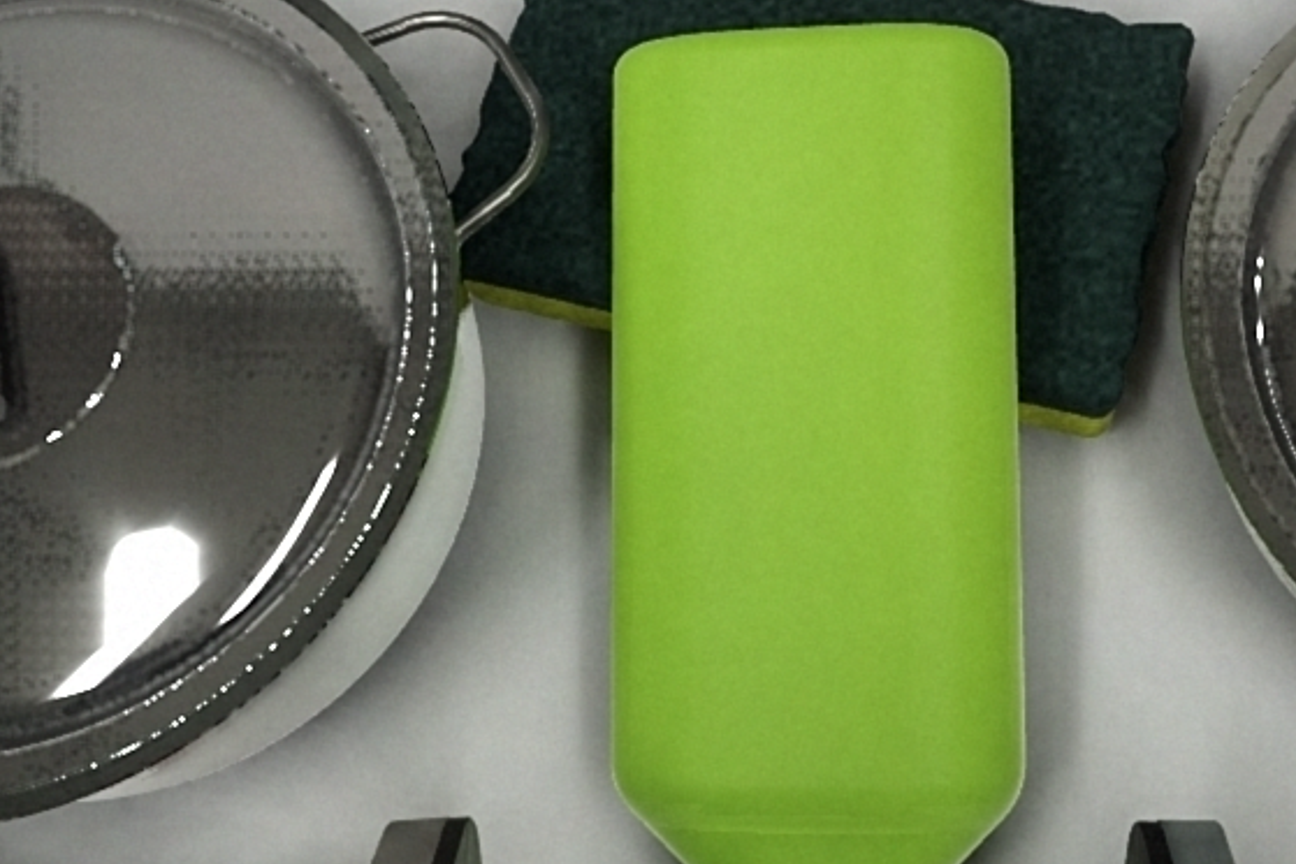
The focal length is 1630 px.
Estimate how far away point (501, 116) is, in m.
0.20
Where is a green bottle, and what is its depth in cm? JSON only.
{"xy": [810, 249], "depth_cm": 16.2}
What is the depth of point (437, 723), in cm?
19.4
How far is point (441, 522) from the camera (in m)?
0.19
